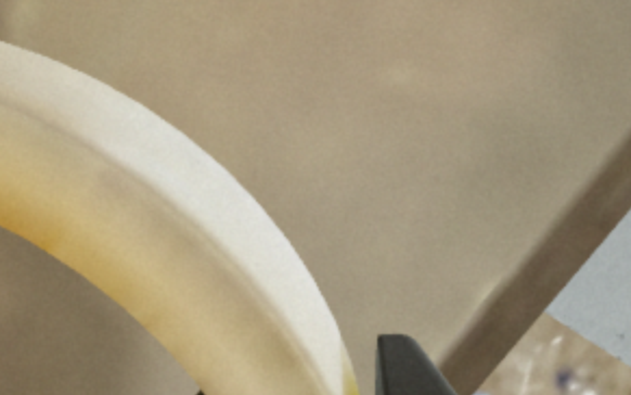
Tell me how far into the scene point (x=514, y=74) sits, measured from the camera.
[A] 23 cm [B] 7 cm [C] 16 cm [D] 11 cm
=> C
Point (x=254, y=383) or point (x=57, y=27), which one's closer?
[A] point (x=254, y=383) [B] point (x=57, y=27)
=> A
quick q: the yellow tape roll located at (x=109, y=168) farther from cam than point (x=393, y=326)?
[A] Yes [B] No
=> B
Give me the range from the camera to point (x=514, y=185).
[A] 43 cm [B] 26 cm [C] 16 cm
=> C
Need depth of point (x=46, y=179) from the camera.
[A] 4 cm [B] 6 cm [C] 20 cm [D] 11 cm
=> B
distance from the yellow tape roll located at (x=109, y=168) to point (x=514, y=74)?
[A] 10 cm [B] 15 cm
=> A
Under 10 cm from the camera, point (x=248, y=363)?
[A] Yes [B] No
=> A
